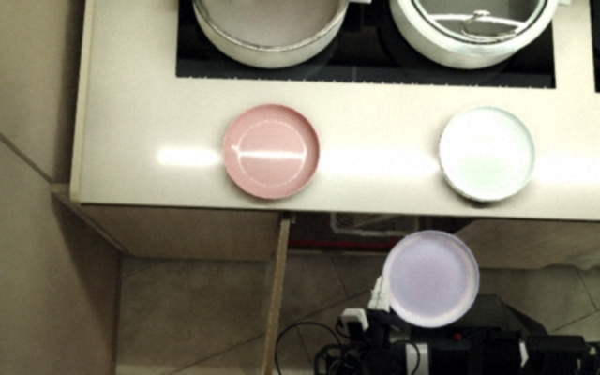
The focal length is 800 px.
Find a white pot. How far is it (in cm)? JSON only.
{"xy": [265, 56], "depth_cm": 158.1}
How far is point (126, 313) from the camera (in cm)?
242.9
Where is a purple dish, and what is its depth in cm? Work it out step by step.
Position in the image: (431, 269)
Edges: (417, 232), (445, 325)
Size in the image = √((445 − 417)² + (325 − 232)²) = 97 px
Real size ≈ 19.4 cm
Distance = focal length × real size / size in the image = 800 × 19.4 / 97 = 160.0 cm
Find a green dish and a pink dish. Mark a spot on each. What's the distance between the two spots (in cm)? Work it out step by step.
Green dish: at (474, 146), depth ≈ 163.3 cm
Pink dish: at (277, 156), depth ≈ 161.5 cm
Offset in the image plane ≈ 40.2 cm
Depth offset = 163.3 − 161.5 = 1.8 cm
Straight-line distance = √(offset in the image plane² + depth offset²) = √(40.2² + 1.8²) = 40.2 cm
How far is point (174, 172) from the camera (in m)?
1.602
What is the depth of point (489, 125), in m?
1.645
